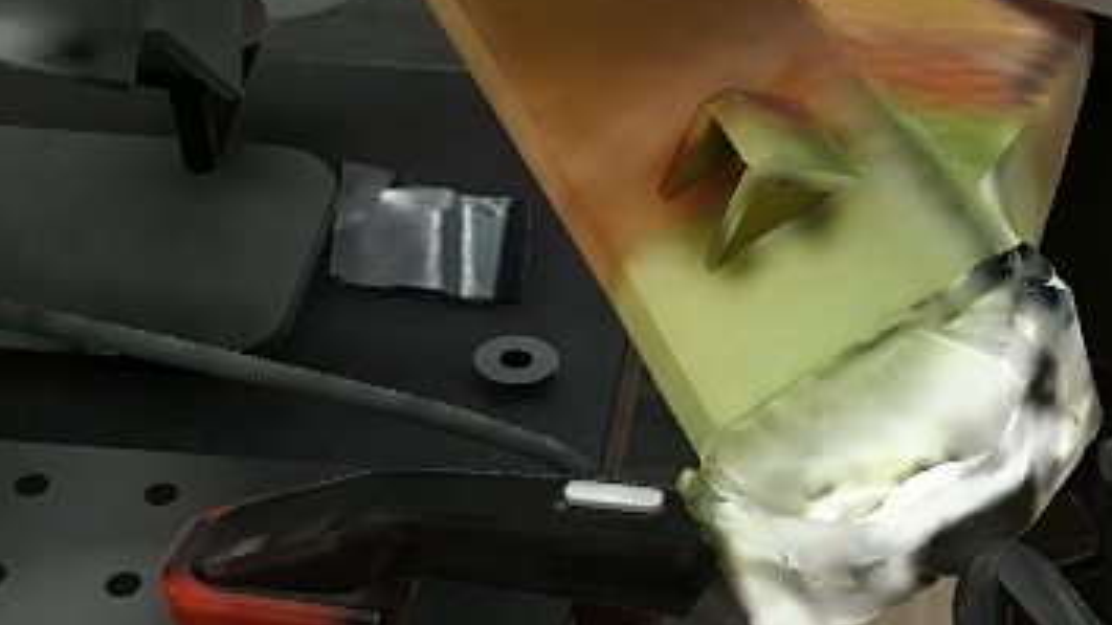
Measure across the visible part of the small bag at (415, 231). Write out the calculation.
Physical span ≈ 4.5 cm
Endpoints: (336, 220), (527, 248)
Apparent span = √((527 - 336)² + (248 - 220)²) = 193 px
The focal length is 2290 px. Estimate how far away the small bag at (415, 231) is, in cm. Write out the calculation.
Depth = focal length × physical span / apparent span = 2290 × 4.5 / 193 = 53.4 cm
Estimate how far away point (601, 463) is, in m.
0.474
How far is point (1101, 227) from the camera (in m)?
0.287
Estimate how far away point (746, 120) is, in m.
0.228
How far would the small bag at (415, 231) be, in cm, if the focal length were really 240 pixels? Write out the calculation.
Depth = focal length × physical span / apparent span = 240 × 4.5 / 193 = 5.6 cm
